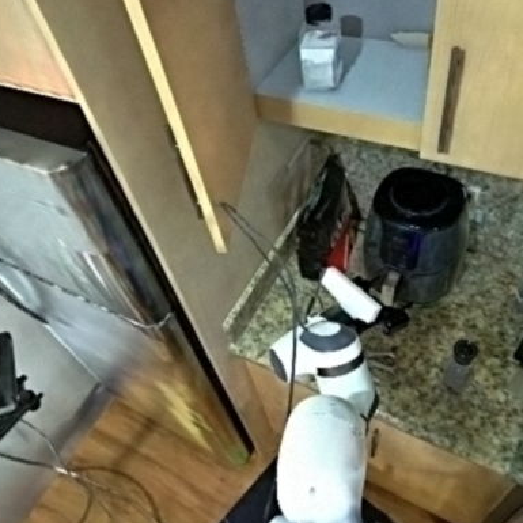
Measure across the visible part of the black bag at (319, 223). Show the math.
Actual size ≈ 35.5 cm
Edge pixels: (300, 275), (341, 169)
Apparent size = √((341 − 300)² + (275 − 169)²) = 114 px
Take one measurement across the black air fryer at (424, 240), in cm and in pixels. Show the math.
Actual size ≈ 27.2 cm
Edge pixels: (365, 230), (465, 247)
Apparent size = √((465 − 365)² + (247 − 230)²) = 101 px
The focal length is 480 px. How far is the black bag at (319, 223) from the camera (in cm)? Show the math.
Distance = focal length × actual size ÷ apparent size = 480 × 35.5 ÷ 114 = 149.5 cm
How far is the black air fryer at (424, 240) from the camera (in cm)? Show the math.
Distance = focal length × actual size ÷ apparent size = 480 × 27.2 ÷ 101 = 129.3 cm
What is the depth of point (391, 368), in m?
1.311
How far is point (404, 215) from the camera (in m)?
1.229
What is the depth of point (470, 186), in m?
1.340
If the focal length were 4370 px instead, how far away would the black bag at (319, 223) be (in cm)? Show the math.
Distance = focal length × actual size ÷ apparent size = 4370 × 35.5 ÷ 114 = 1360.8 cm
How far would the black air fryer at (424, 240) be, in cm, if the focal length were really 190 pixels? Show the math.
Distance = focal length × actual size ÷ apparent size = 190 × 27.2 ÷ 101 = 51.2 cm
